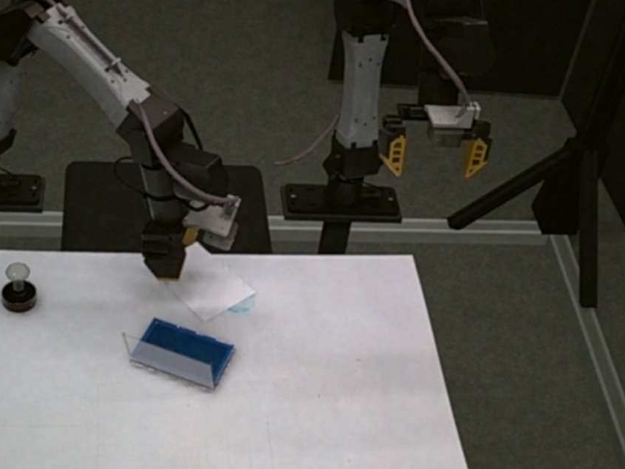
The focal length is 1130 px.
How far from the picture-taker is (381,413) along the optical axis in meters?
1.66

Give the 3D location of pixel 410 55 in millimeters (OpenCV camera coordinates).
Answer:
(300, -549, 3457)

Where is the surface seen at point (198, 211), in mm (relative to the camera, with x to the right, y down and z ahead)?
(-162, -33, 1593)

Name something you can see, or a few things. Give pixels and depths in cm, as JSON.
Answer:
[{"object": "white paper sheet", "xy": [211, 278], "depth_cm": 181.6}, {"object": "black stamp", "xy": [26, 297], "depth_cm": 170.3}]

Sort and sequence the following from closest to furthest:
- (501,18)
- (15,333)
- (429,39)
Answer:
(429,39)
(15,333)
(501,18)

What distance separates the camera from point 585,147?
9.396 feet

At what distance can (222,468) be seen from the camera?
1.55 metres

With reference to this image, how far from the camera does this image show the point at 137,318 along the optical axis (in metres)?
1.73

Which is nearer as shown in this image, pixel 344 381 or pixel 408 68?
pixel 344 381

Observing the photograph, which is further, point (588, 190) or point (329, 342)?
point (588, 190)

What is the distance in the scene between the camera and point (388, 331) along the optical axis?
1782 mm

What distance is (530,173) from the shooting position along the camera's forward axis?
2.94 metres

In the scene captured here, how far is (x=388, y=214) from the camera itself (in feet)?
6.50

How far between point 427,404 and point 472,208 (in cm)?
137.8

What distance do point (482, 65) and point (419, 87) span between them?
116mm

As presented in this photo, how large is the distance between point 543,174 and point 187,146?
1.54m

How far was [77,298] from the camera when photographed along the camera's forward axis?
174.4cm

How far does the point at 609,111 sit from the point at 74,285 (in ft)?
5.12
